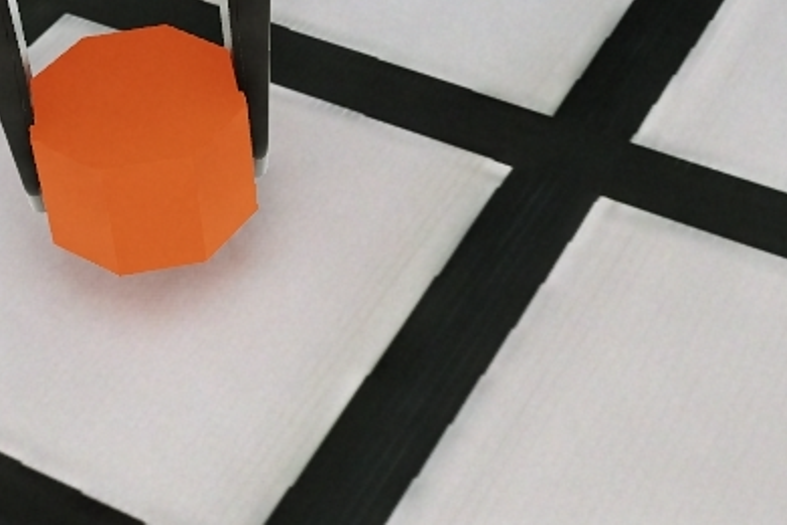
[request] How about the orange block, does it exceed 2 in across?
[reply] no
